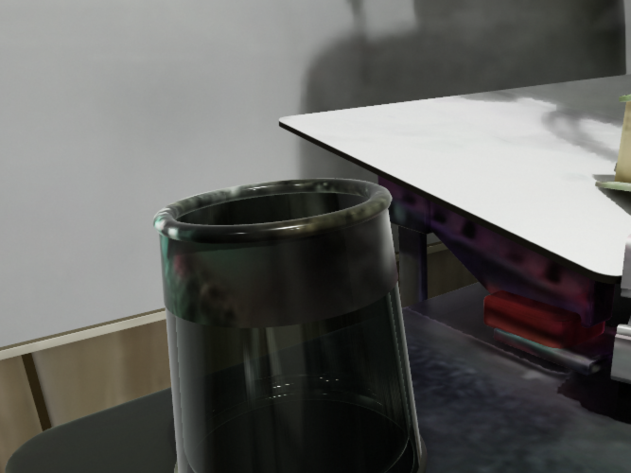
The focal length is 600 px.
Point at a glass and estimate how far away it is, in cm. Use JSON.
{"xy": [270, 417], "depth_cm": 12.3}
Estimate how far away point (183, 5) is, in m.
0.44
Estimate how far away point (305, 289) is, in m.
0.12
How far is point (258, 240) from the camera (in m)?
0.11
